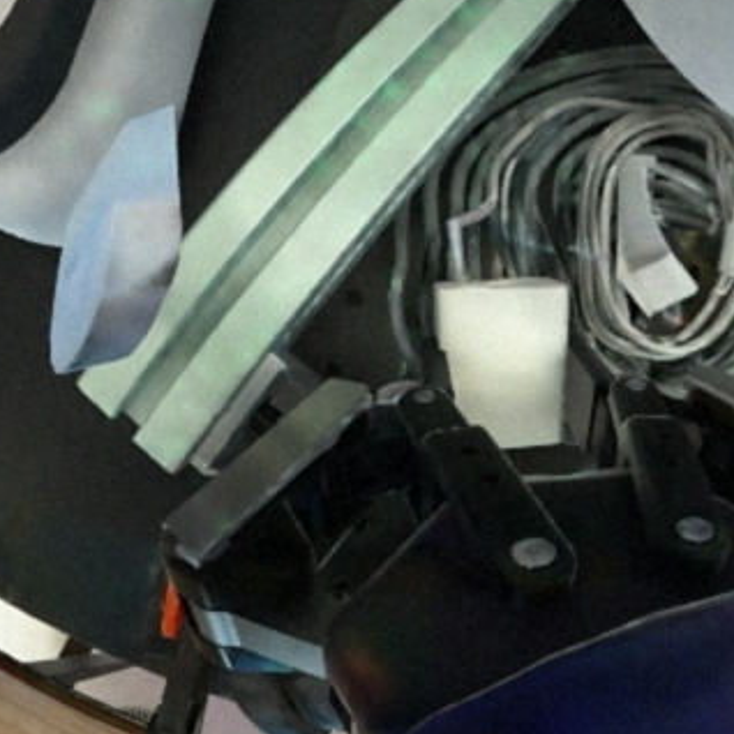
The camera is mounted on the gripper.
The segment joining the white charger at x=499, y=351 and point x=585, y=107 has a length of 10.6 centimeters.
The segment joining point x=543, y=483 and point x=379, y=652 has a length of 4.5 centimeters.
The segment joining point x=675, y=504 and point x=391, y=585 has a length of 4.5 centimeters.
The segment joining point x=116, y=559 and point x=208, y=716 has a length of 102.3 centimeters.
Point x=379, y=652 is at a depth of 6.6 centimeters.
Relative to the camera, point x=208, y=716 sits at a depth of 96.7 centimeters.
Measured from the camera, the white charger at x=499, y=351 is 15.3 centimeters away.
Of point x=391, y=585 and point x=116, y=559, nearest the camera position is point x=391, y=585.
